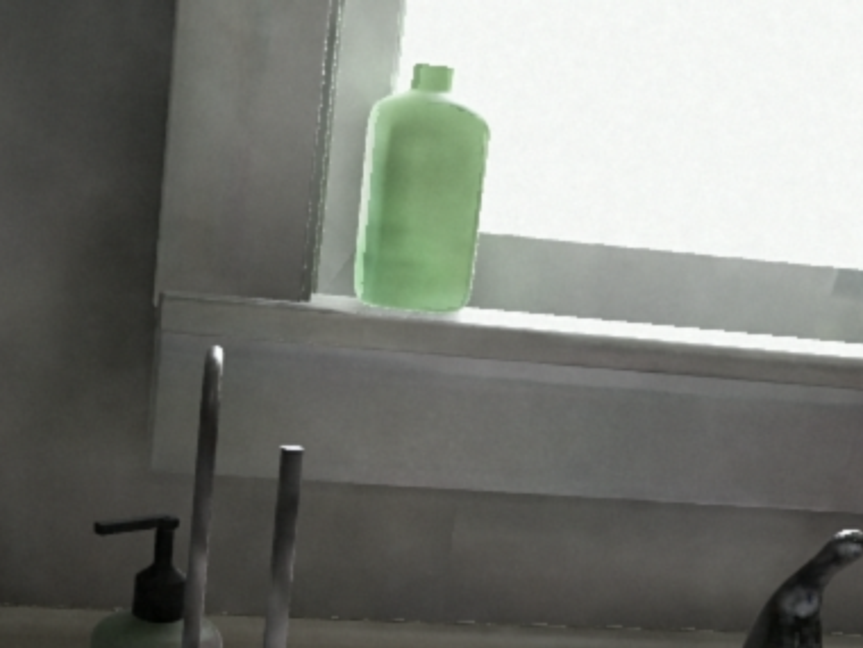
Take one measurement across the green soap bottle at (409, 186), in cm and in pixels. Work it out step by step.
Real size ≈ 7.1 cm
Edge pixels: (363, 181), (483, 194)
Apparent size = √((483 − 363)² + (194 − 181)²) = 121 px
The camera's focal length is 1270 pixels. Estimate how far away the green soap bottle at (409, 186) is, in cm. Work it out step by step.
Distance from the camera = focal length × real size ÷ apparent size = 1270 × 7.1 ÷ 121 = 74.5 cm
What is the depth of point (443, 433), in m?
0.77
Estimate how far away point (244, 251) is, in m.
0.73
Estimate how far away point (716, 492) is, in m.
0.82
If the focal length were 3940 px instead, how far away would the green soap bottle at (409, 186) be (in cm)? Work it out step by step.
Distance from the camera = focal length × real size ÷ apparent size = 3940 × 7.1 ÷ 121 = 231.2 cm
